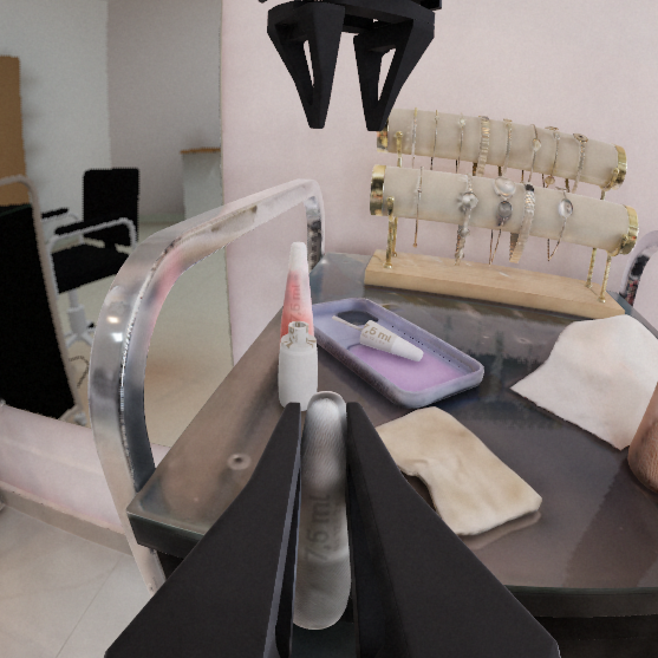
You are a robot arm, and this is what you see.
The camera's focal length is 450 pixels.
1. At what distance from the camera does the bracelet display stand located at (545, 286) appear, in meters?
0.470 meters
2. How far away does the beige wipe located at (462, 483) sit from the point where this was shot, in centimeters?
19.8 centimeters
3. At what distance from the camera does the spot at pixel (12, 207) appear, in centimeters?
69.9 centimeters
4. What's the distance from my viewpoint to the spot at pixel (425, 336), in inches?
13.6 inches
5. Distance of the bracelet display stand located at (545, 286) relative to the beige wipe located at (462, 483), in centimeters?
34.8 centimeters
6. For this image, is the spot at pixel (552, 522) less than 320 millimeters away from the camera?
yes
